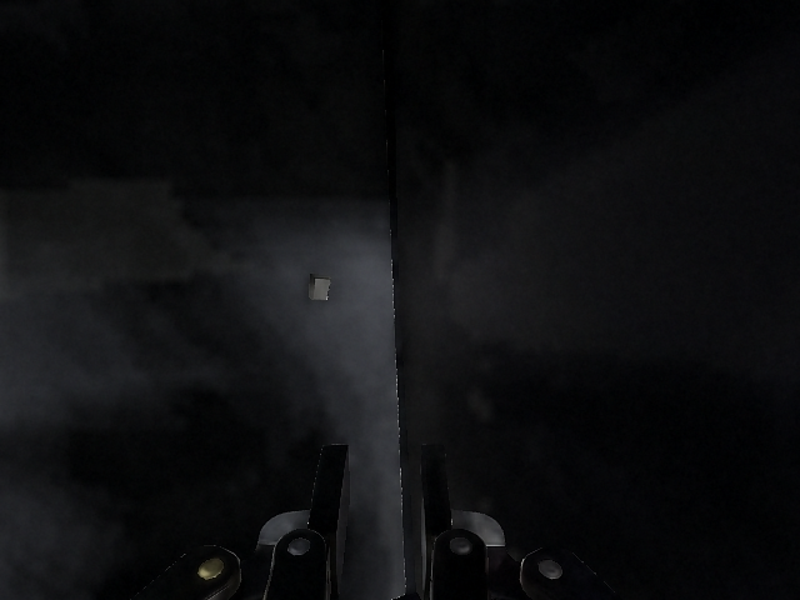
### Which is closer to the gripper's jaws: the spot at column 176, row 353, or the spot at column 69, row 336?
spot at column 176, row 353

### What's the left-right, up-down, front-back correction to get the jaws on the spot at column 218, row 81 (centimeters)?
7.2 left / 11.1 up / 11.3 forward

